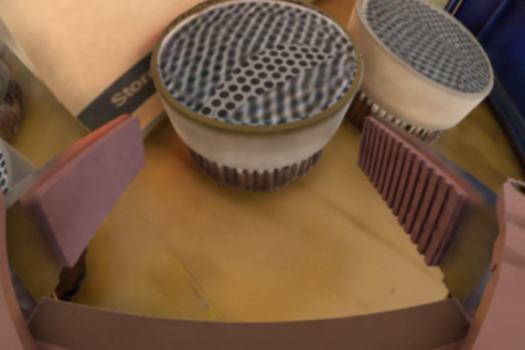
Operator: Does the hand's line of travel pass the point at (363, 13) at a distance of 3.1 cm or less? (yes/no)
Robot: No.
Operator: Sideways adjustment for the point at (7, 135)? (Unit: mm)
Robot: Left: 182 mm.
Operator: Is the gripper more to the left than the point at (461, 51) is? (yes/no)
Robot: Yes.
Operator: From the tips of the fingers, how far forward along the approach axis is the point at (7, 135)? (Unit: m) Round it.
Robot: 0.04 m.
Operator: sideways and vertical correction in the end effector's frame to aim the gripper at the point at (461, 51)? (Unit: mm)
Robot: Right: 108 mm / up: 42 mm.
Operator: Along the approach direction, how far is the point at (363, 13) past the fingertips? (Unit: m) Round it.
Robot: 0.02 m.
